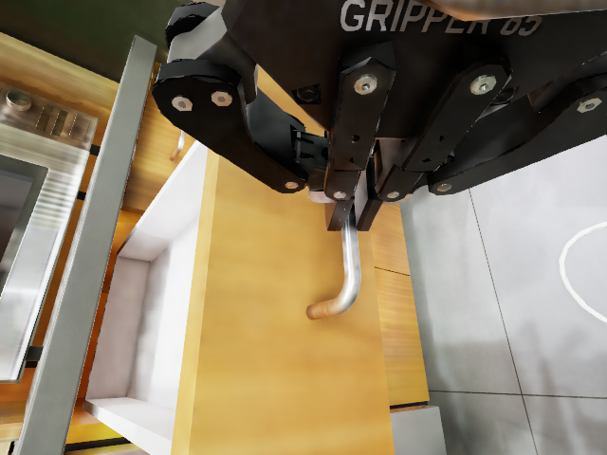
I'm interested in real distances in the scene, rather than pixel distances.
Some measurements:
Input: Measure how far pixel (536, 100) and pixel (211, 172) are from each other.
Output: 5.5 in
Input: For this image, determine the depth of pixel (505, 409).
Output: 28.6 in
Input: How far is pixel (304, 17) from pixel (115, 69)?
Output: 28.9 in
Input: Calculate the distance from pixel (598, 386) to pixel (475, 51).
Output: 32.8 in
